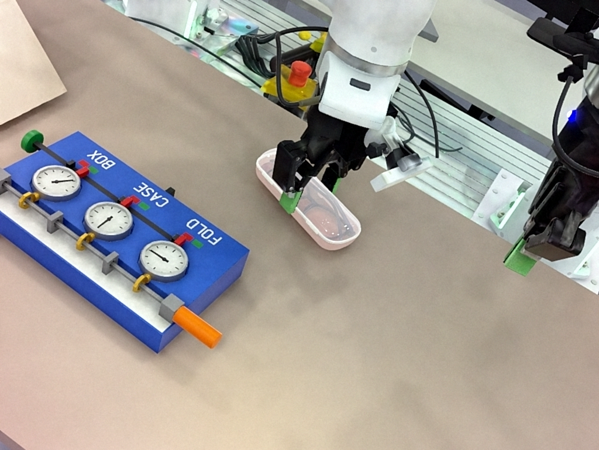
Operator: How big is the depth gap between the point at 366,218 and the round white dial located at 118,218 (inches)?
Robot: 8 in
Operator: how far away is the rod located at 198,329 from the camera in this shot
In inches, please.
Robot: 24 in
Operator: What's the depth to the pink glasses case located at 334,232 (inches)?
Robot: 30 in
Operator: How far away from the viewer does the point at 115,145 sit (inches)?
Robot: 32 in
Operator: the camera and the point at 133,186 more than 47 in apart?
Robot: No
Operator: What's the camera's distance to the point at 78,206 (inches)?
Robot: 26 in
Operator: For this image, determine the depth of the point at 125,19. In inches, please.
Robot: 40 in
